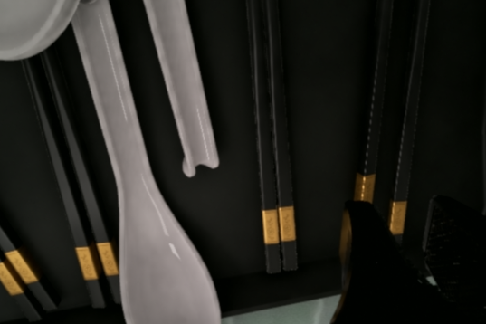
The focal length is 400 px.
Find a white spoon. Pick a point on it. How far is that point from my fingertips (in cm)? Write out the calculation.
Where the fingertips would meet: at (395, 225), depth ≈ 13.0 cm
White spoon: at (181, 73), depth ≈ 14.5 cm
Forward = object depth - fingertip depth = 14.5 - 13.0 = 1.5 cm
Right of the fingertips ≈ -7.3 cm
Down from the fingertips ≈ -5.3 cm
Straight-line distance = sqrt(forward^2 + right^2 + down^2) = sqrt(1.5^2 + (-7.3)^2 + (-5.3)^2) = 9.1 cm
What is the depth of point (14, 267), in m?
0.177
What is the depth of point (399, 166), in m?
0.177
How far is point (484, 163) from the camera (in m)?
0.185
